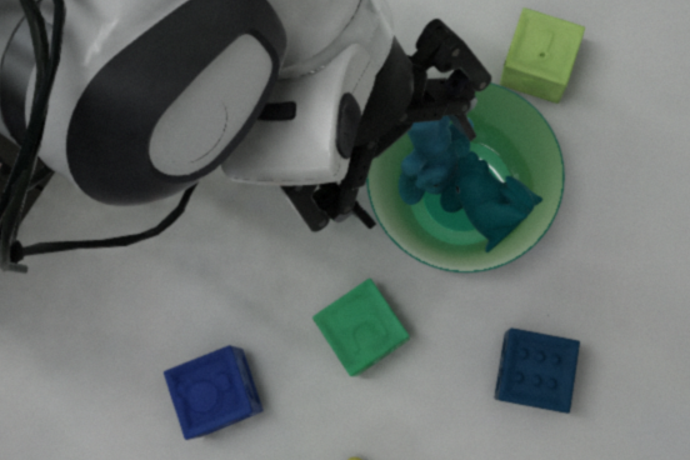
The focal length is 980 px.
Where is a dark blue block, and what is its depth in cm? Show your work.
Location: (540, 384)
Edge pixels: (500, 363), (574, 377)
Size in pixels = √((574 − 500)² + (377 − 363)²) = 75 px
Physical size ≈ 5.8 cm
Distance from the camera = focal length × physical size ÷ size in pixels = 980 × 5.8 ÷ 75 = 75.8 cm
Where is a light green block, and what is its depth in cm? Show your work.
Location: (530, 71)
Edge pixels: (510, 45), (572, 66)
Size in pixels = √((572 − 510)² + (66 − 45)²) = 65 px
Physical size ≈ 5.4 cm
Distance from the camera = focal length × physical size ÷ size in pixels = 980 × 5.4 ÷ 65 = 81.4 cm
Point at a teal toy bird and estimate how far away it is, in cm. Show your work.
Location: (500, 205)
Edge pixels: (457, 168), (516, 227)
Size in pixels = √((516 − 457)² + (227 − 168)²) = 83 px
Physical size ≈ 6.8 cm
Distance from the camera = focal length × physical size ÷ size in pixels = 980 × 6.8 ÷ 83 = 80.3 cm
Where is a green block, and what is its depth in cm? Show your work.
Location: (358, 335)
Edge pixels: (340, 297), (381, 358)
Size in pixels = √((381 − 340)² + (358 − 297)²) = 73 px
Physical size ≈ 5.6 cm
Distance from the camera = focal length × physical size ÷ size in pixels = 980 × 5.6 ÷ 73 = 75.2 cm
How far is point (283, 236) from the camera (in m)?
0.824
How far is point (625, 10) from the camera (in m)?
0.873
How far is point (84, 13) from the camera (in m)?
0.387
